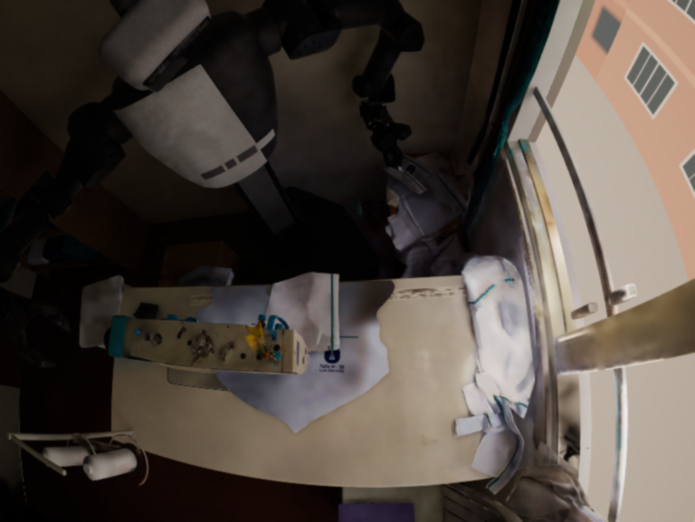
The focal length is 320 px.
I'd like to know which is nearer the camera: the hanging dark teal fabric at (532, 52) or the spot at pixel (205, 314).
the hanging dark teal fabric at (532, 52)
I'd like to know which is nearer the camera: the white garment panel at (290, 405) or the spot at pixel (141, 188).
the white garment panel at (290, 405)
I'd like to know which is nearer the camera: the spot at pixel (200, 170) or the spot at pixel (267, 47).
the spot at pixel (267, 47)
